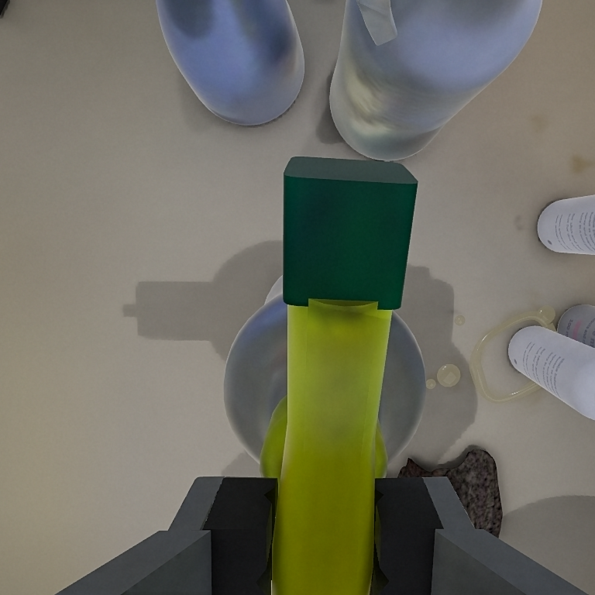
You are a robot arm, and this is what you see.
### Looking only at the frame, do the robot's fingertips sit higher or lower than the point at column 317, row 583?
higher

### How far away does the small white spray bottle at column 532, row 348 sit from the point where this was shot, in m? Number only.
0.290

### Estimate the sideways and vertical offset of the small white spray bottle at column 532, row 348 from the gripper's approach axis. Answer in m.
right by 0.139, then down by 0.022

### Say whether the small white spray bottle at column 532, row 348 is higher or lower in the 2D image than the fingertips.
higher

